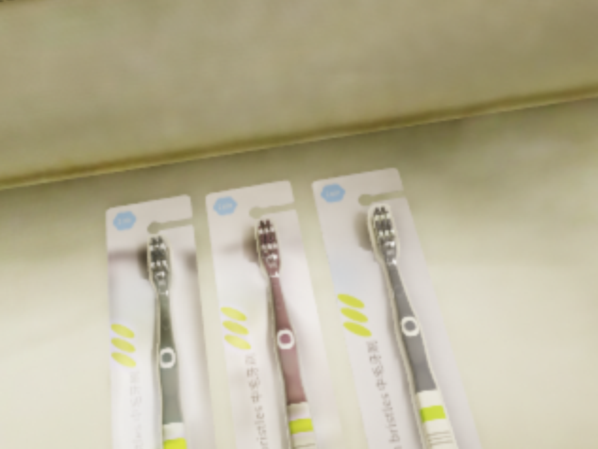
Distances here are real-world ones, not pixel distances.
Judging from the image, how far is point (97, 268) from point (163, 125)?
10.4 cm.
From where this photo was taken, how far away is point (532, 83)?
47.8 cm.
Please determine how far apart point (529, 302) and point (419, 244) are.
6.9 cm.
